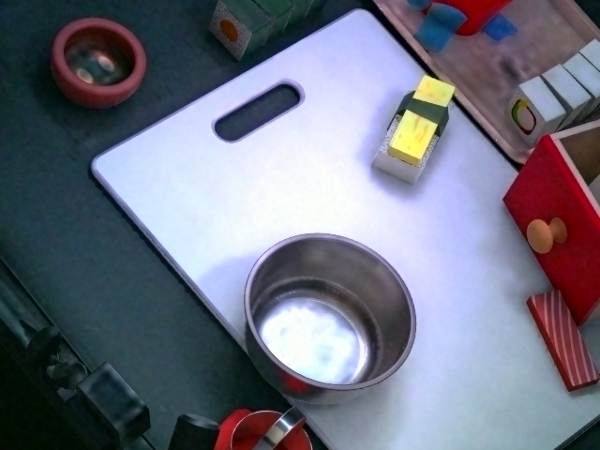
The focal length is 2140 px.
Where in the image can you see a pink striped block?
[555,313]

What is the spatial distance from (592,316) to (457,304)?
0.325 ft

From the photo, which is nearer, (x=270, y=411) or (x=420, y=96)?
(x=270, y=411)

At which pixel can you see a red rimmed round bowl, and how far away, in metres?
(109, 76), 1.554 metres

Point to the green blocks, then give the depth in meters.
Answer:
(242, 19), 1.579 meters

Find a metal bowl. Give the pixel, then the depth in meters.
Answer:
(365,327), 1.501 meters

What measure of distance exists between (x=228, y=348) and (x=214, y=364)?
17 millimetres

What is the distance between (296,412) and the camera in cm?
137.0

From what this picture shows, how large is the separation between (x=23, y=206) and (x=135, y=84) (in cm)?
12.3

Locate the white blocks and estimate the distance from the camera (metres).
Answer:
[541, 113], 1.606 metres

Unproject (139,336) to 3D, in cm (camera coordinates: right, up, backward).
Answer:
(-11.0, -7.6, -146.3)

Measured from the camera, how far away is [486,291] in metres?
1.55

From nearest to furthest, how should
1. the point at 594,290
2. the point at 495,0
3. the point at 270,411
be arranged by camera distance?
the point at 270,411, the point at 594,290, the point at 495,0

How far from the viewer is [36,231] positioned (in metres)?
1.49

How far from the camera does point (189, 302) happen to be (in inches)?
58.57

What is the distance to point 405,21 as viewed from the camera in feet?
5.47

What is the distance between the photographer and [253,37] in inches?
62.32

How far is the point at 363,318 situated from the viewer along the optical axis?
1503 mm

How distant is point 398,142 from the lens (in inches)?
61.21

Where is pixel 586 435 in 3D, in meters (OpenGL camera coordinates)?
(0.203, -0.149, -1.516)

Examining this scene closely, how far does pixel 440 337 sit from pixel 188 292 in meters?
0.18
